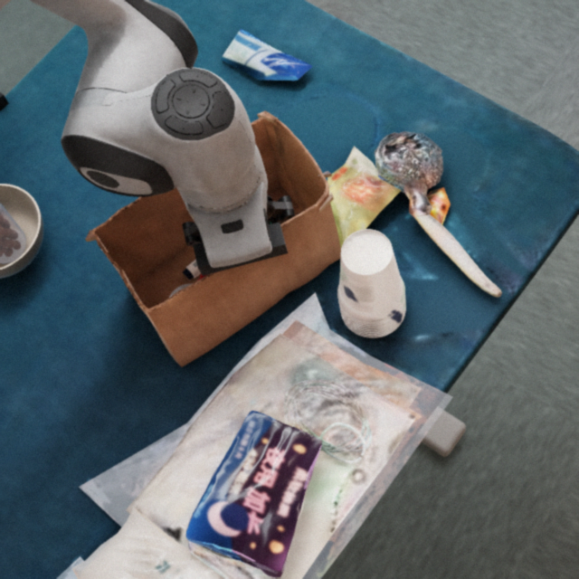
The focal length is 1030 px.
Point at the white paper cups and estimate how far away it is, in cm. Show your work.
Position in the image: (378, 283)
Endpoints: (338, 285), (403, 281)
Size in the image = sqrt((403 - 338)**2 + (285 - 281)**2) = 65 px
Physical size ~ 7.2 cm
Distance = focal length * physical size / size in the image = 1030 * 7.2 / 65 = 114.1 cm
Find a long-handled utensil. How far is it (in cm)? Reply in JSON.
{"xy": [394, 156], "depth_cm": 120.1}
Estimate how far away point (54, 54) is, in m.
1.401
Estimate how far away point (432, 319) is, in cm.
117.1
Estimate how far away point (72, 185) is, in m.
1.307
